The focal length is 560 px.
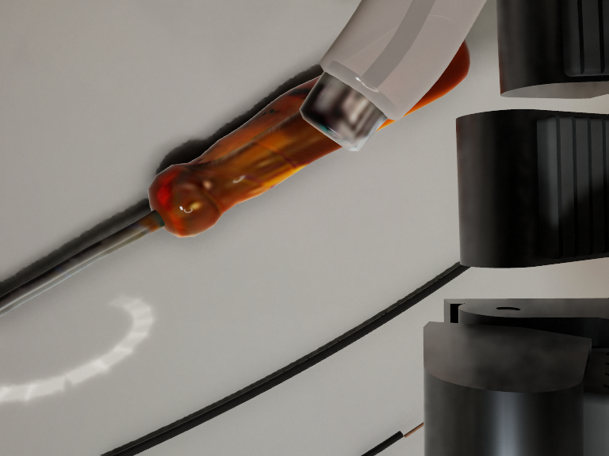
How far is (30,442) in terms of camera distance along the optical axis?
0.538 ft

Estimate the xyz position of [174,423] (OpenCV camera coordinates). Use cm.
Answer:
(-4.2, 6.3, 18.0)

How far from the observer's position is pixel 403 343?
0.209 meters

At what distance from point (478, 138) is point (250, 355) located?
12.5 centimetres

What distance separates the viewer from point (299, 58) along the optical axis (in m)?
0.167

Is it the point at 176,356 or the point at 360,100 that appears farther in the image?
the point at 176,356

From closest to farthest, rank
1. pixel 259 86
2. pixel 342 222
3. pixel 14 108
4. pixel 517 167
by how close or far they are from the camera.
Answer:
pixel 517 167 → pixel 14 108 → pixel 259 86 → pixel 342 222

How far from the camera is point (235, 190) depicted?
0.503ft

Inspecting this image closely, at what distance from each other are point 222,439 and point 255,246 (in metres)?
0.068

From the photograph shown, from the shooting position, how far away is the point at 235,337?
181 mm

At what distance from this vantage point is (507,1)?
3.76 inches

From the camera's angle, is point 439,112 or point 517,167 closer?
point 517,167

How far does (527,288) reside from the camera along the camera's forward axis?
227 mm

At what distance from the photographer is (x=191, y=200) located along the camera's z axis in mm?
148

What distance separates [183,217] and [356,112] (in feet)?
0.233

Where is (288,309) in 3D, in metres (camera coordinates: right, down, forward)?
(-0.005, 0.027, 0.186)

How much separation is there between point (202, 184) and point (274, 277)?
4.6 cm
